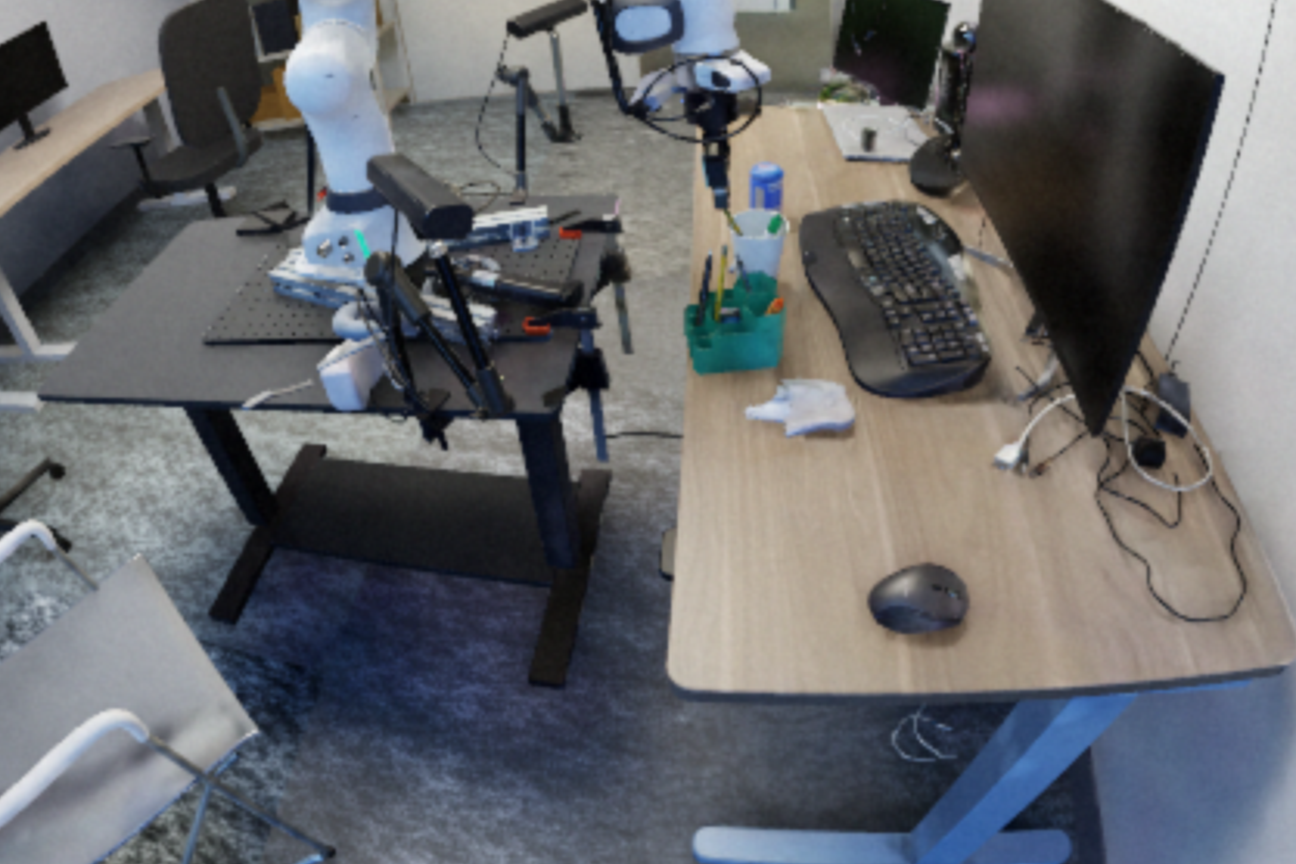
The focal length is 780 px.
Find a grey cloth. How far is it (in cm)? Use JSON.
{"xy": [837, 411], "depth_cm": 90.7}
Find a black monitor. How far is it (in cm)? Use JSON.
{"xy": [1052, 69], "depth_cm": 79.2}
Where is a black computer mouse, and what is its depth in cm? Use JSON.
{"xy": [933, 610], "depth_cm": 67.7}
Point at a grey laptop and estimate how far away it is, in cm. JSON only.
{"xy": [896, 141], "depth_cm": 148.5}
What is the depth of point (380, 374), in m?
1.071
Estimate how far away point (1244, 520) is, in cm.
71.4
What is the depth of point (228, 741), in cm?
98.1
